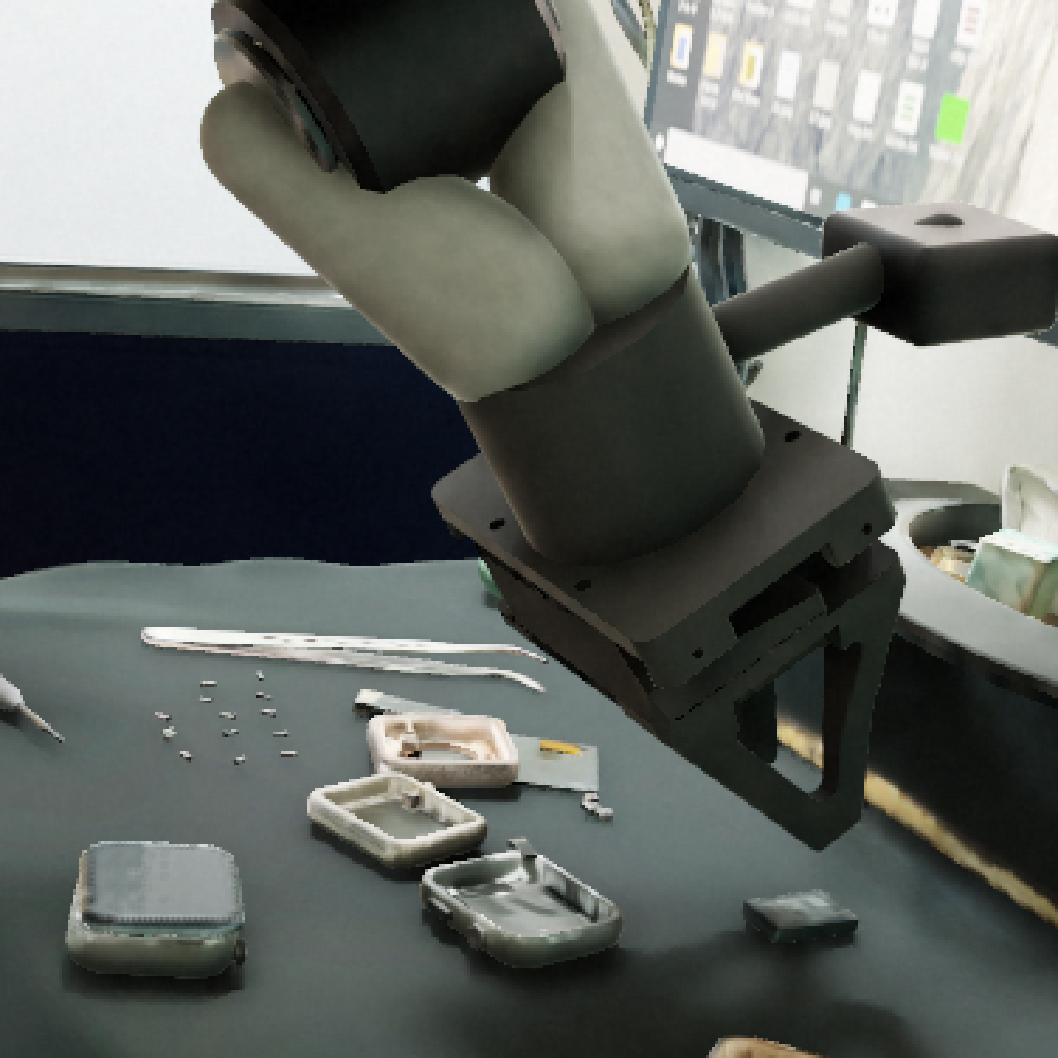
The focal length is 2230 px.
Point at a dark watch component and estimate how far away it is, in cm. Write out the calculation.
Position in the image: (195, 882)
Edge pixels: (79, 889), (241, 889)
Apparent size = 241 - 79 = 162 px
Physical size: about 3.5 cm
Depth = focal length * physical size / apparent size = 2230 * 3.5 / 162 = 48.2 cm
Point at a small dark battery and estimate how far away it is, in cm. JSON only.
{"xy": [803, 918], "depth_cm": 55.9}
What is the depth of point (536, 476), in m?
0.458
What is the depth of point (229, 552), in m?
0.804
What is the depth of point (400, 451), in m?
0.829
